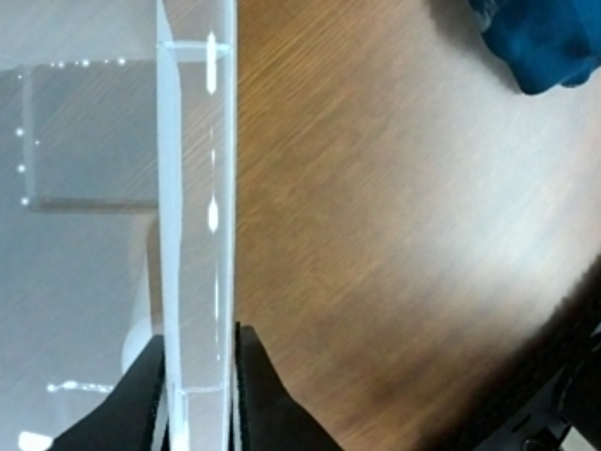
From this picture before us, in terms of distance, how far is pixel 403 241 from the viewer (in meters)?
0.223

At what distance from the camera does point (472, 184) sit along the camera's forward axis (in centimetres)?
22.2

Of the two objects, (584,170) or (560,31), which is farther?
(584,170)

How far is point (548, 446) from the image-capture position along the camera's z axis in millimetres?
234

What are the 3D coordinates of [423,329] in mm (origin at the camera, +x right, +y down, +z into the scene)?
(72, 59, 241)

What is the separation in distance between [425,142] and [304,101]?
0.065 meters

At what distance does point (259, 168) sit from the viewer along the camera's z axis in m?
0.200

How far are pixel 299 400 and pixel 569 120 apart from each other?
0.224 m

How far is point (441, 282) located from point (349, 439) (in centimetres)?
11.3

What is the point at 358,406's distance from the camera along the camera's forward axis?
0.249 meters

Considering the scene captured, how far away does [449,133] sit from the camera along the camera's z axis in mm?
212

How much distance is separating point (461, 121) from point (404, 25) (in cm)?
5.6

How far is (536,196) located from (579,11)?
0.109 m

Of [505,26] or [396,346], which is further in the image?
[396,346]

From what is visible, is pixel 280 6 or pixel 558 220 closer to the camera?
pixel 280 6

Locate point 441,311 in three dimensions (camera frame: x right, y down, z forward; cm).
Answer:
(8.1, 5.0, 24.0)

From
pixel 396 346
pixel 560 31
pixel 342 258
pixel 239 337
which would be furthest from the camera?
pixel 396 346

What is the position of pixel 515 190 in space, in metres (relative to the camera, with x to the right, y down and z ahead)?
(0.123, -0.015, 0.229)

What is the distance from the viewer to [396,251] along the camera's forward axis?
0.224 meters

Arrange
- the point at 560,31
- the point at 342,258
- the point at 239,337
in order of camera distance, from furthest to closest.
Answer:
the point at 342,258, the point at 560,31, the point at 239,337

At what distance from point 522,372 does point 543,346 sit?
0.022m

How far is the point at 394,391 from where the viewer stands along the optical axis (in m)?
0.251

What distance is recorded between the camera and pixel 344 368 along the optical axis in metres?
0.239
